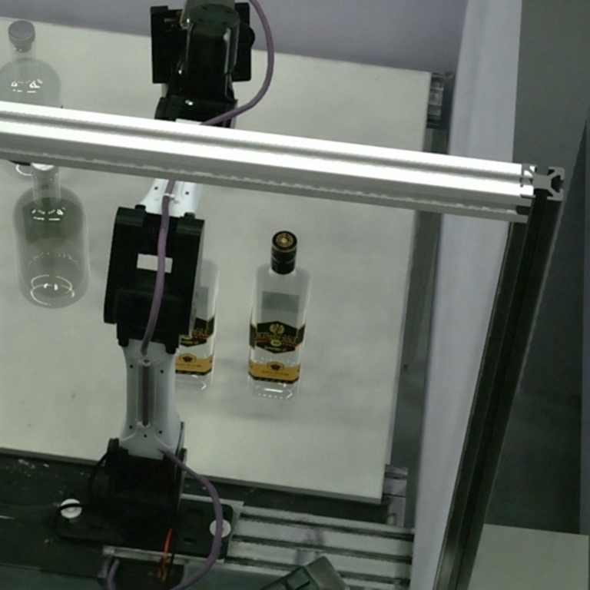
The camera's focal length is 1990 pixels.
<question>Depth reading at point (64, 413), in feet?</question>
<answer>about 8.0 ft</answer>
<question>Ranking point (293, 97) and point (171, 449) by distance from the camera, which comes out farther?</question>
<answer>point (293, 97)</answer>
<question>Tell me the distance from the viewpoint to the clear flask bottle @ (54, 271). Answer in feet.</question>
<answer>about 8.1 ft</answer>
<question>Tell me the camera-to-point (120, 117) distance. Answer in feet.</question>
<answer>about 4.6 ft</answer>
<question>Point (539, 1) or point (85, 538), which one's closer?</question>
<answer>point (85, 538)</answer>
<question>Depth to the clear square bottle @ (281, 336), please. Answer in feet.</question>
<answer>about 7.7 ft</answer>
